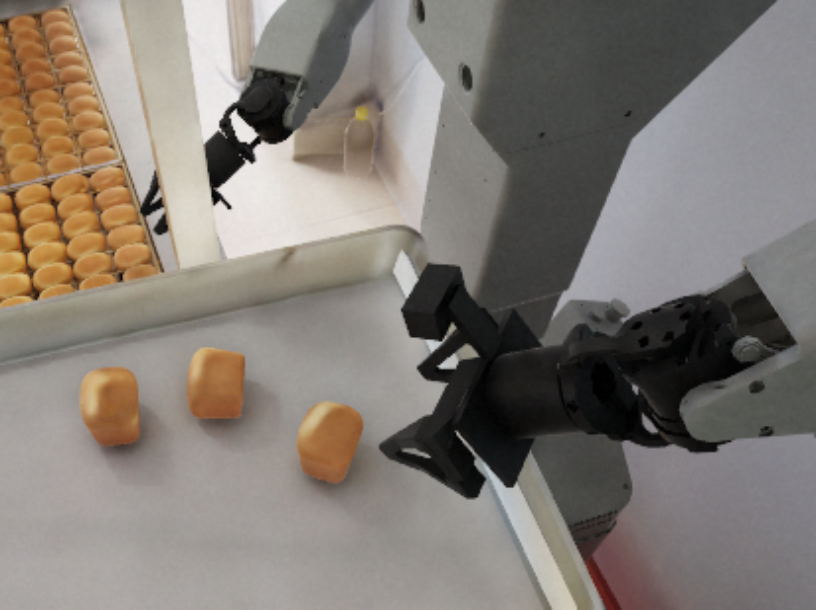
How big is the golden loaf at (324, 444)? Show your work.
True size: about 6.4 cm
Endpoints: (314, 477), (339, 402)
Size in the image = sqrt((339 - 314)^2 + (477 - 402)^2) = 79 px
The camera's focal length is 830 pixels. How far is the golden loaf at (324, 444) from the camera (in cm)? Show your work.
Depth = focal length * true size / size in the image = 830 * 6.4 / 79 = 67.2 cm
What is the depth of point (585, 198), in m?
1.004
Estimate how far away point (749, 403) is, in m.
0.410
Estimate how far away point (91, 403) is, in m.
0.670
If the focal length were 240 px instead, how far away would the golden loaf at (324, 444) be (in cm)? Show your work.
Depth = focal length * true size / size in the image = 240 * 6.4 / 79 = 19.4 cm
